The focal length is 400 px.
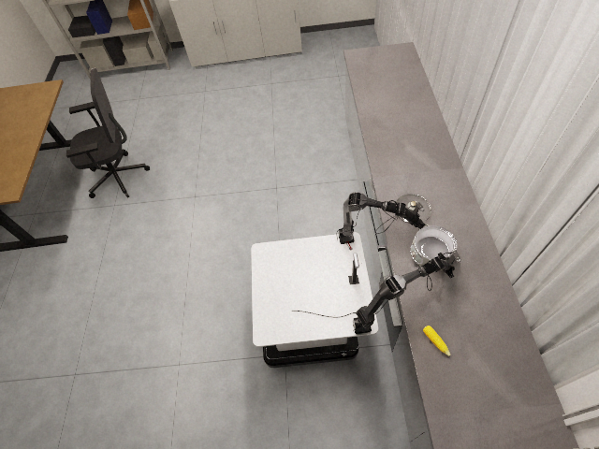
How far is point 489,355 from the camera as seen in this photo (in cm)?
205.1

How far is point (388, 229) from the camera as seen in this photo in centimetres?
251.7

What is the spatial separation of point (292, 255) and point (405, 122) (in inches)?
53.82

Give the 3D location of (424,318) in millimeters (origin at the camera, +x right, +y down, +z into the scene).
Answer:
(680, 512, 2186)

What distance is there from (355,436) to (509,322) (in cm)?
127.1

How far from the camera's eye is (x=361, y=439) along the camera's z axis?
2647mm

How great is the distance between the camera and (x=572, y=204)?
5.479ft

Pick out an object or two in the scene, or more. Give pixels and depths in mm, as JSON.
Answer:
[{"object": "yellow corn", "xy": [440, 344], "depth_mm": 2060}]

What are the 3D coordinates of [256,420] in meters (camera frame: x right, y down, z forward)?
(-0.293, 1.349, 2.761)

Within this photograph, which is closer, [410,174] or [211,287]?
[410,174]

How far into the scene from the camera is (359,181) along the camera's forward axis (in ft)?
11.799

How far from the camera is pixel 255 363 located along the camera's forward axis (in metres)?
2.976

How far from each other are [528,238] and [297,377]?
178.6cm

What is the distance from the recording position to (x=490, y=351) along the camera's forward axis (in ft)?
6.768

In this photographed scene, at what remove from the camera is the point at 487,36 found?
228.7cm

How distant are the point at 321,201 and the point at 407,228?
1.351 meters

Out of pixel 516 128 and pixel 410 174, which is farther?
pixel 410 174

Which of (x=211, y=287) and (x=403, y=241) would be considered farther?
(x=211, y=287)
